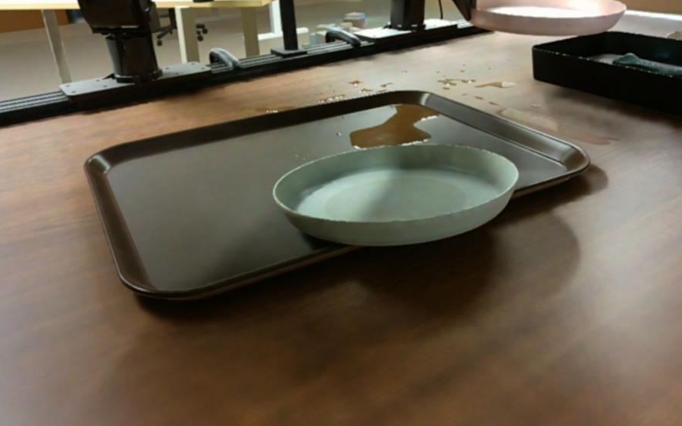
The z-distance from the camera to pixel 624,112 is 647 millimetres.
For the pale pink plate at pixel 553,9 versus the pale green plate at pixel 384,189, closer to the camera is the pale green plate.
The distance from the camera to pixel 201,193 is 489 millimetres.
